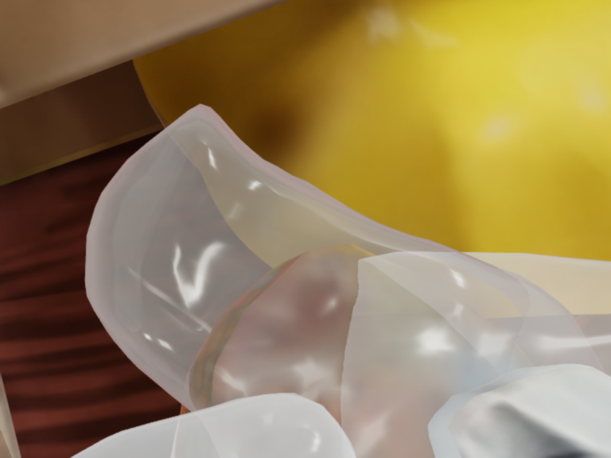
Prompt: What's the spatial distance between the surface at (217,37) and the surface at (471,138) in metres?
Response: 0.111 m.

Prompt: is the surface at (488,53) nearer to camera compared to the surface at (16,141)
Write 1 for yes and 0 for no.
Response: 1

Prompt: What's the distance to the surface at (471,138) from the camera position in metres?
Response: 0.536 m.

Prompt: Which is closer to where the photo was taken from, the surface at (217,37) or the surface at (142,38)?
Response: The surface at (142,38).

